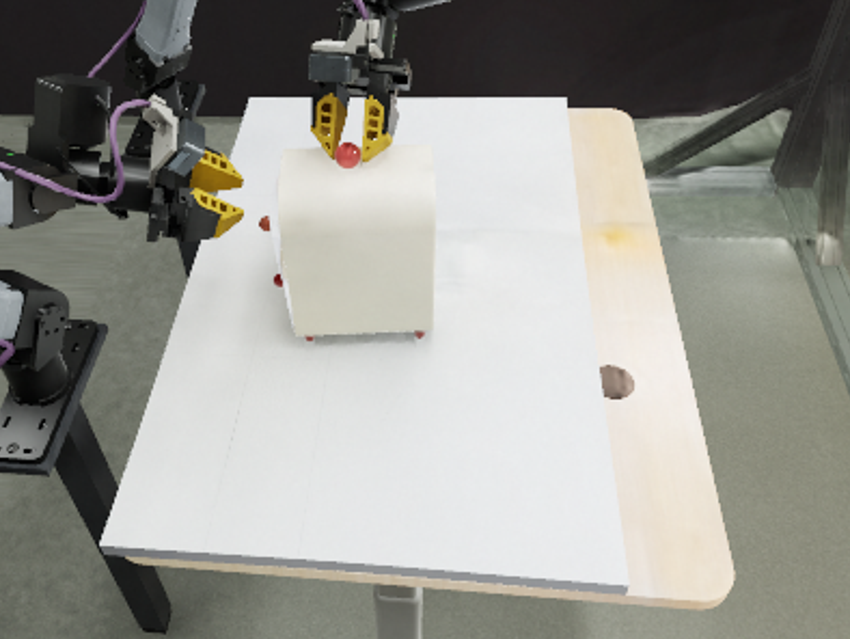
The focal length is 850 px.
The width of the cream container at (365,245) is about 16.6 cm.
